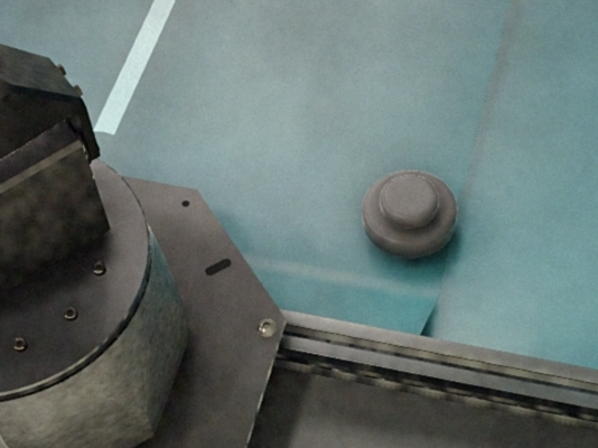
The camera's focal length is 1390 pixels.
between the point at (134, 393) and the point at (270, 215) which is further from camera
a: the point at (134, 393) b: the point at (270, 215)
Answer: b: the point at (270, 215)
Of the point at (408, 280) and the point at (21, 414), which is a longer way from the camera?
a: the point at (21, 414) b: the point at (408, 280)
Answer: b: the point at (408, 280)
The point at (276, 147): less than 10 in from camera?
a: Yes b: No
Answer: b: No
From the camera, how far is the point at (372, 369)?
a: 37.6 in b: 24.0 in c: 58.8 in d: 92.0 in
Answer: b: 24.0 in
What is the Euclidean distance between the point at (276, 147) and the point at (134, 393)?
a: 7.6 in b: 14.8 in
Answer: a: 7.6 in
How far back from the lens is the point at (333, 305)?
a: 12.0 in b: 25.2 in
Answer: b: 25.2 in
